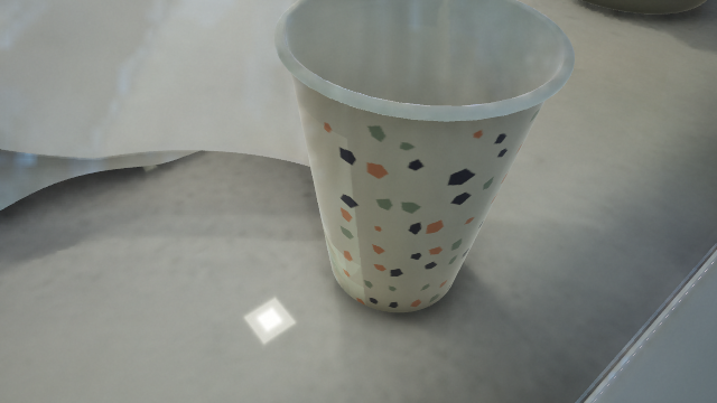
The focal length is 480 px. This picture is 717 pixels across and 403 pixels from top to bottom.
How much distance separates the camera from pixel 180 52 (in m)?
0.278

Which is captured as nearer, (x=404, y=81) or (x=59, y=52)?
(x=404, y=81)

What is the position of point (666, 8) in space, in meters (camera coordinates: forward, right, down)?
(0.413, 0.265, -0.166)

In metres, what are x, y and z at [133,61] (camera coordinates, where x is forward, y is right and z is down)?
(0.271, -0.127, -0.080)

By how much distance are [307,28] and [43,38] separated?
0.174m

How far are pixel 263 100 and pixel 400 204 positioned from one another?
0.133 m

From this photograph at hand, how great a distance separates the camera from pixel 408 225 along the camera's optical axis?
0.153 m

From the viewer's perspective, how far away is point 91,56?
25.9 centimetres

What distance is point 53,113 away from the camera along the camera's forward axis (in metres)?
0.227

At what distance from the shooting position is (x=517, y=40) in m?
0.163

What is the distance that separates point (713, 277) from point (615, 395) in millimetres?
37

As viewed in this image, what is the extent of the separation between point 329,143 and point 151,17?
22.5 centimetres

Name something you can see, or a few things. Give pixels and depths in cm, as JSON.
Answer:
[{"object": "speckled white cup", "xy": [431, 130], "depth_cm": 12.0}]

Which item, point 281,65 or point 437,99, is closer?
point 437,99

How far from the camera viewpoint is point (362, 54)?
186 millimetres

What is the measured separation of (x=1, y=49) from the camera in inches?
9.20

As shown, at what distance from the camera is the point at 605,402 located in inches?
3.04

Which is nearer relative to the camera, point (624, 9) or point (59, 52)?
point (59, 52)
